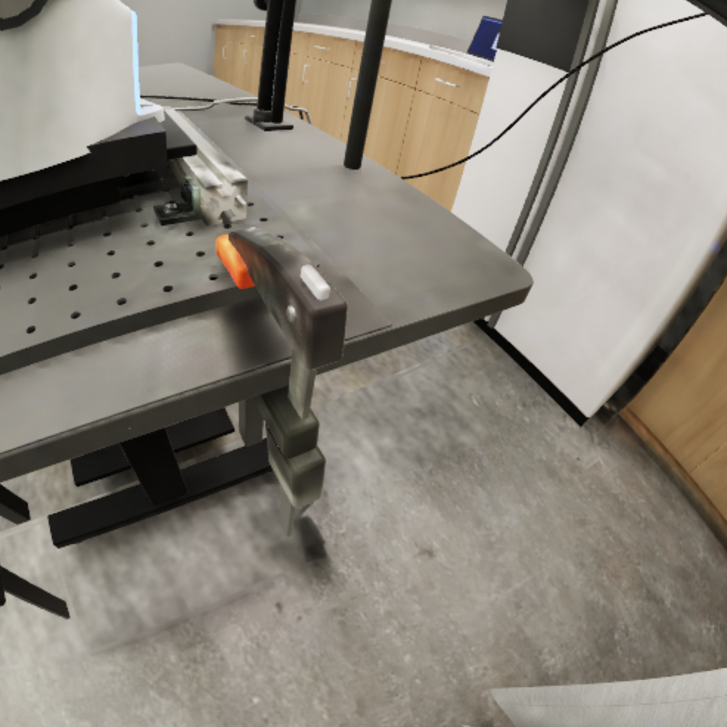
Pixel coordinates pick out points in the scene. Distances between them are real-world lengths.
<question>Say how far the spot at (474, 453) is from the spot at (431, 595).</question>
<answer>43 centimeters.</answer>
<question>What is the distance between the camera and the spot at (56, 223)?</question>
<answer>22 centimeters.</answer>
<question>Tell me the distance between the camera and the spot at (474, 453).</question>
<answer>112 centimeters.</answer>
<question>Quick one: depth of the spot at (615, 205)?</question>
<answer>89 centimeters.</answer>
